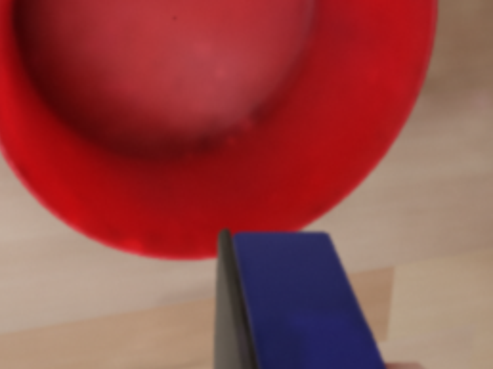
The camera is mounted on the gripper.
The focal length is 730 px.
Does point (x=199, y=12) lie closer than 10 cm to the tips of the claw? Return a boolean.
False
Say how far the tool tip is from point (x=300, y=48). I need it in centimetres. Digits only.
16.7
